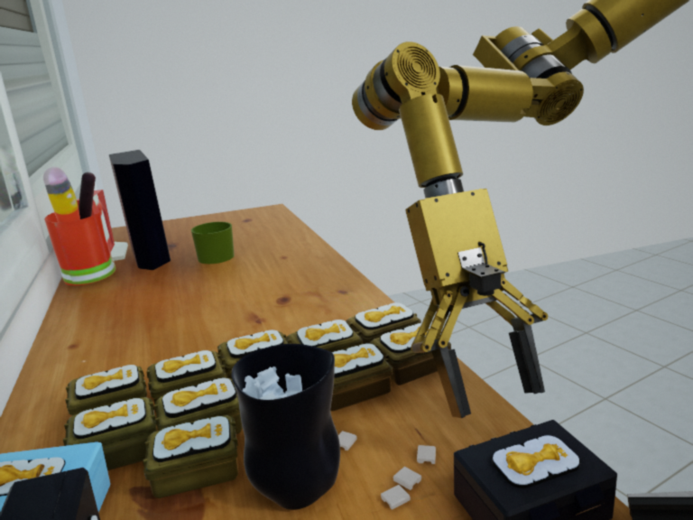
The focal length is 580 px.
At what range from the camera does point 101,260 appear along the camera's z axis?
1.206 m

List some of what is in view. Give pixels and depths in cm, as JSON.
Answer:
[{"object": "red cup", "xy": [84, 239], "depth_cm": 116.7}, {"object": "olive box", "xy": [196, 452], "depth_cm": 59.6}, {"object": "black container", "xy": [294, 437], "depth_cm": 54.2}]

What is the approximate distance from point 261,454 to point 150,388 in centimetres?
24.1

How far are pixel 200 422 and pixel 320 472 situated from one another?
5.99 inches

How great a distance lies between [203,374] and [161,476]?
0.174 m

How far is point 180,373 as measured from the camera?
2.415ft

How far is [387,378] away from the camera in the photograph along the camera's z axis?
739mm

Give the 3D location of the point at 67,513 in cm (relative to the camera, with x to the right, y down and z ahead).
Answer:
(-20.5, 18.6, 42.5)

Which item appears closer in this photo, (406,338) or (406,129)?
(406,129)

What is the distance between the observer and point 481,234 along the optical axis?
24.19 inches

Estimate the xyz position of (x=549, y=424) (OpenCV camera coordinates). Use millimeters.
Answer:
(205, 166, 585)

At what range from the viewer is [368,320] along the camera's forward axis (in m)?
0.841

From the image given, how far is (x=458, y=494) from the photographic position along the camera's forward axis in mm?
562

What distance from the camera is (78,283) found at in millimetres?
1186

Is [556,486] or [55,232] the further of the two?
[55,232]

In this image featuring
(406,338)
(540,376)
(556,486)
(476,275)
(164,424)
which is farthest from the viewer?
(406,338)

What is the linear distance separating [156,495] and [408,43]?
0.551 m

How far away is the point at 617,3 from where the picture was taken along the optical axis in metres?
0.772
